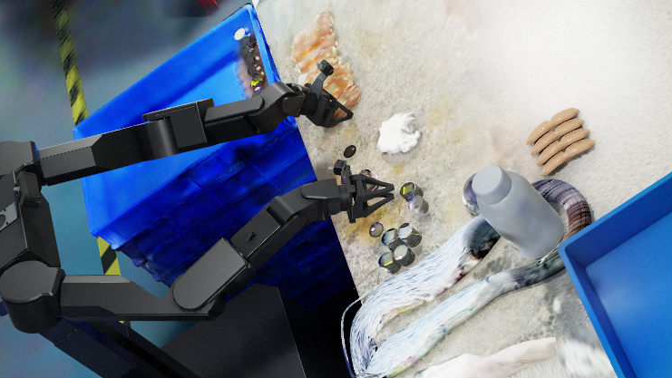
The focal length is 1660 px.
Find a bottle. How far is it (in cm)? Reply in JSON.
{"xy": [539, 218], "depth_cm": 322.7}
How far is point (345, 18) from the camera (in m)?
3.992
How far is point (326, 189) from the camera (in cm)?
349.4
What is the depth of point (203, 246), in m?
4.330
